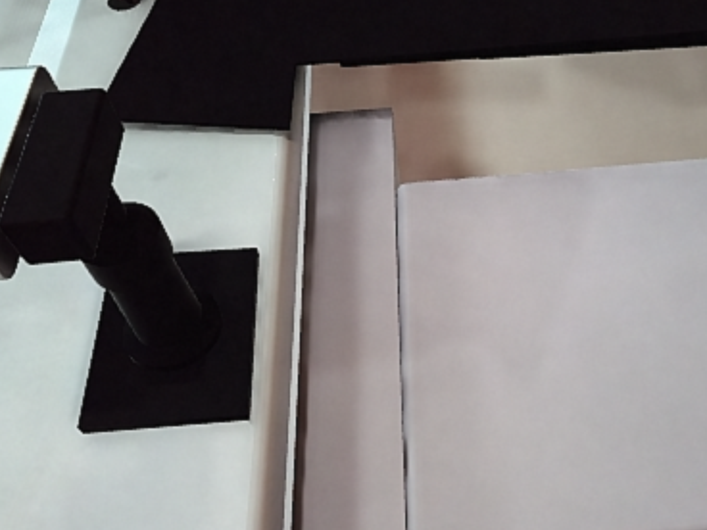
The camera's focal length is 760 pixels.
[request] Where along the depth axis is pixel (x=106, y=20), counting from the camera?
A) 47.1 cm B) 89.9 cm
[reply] A
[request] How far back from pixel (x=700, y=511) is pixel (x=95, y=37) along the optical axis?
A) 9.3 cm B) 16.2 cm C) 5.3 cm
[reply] B
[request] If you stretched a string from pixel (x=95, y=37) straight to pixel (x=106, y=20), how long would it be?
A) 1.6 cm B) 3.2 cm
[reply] A
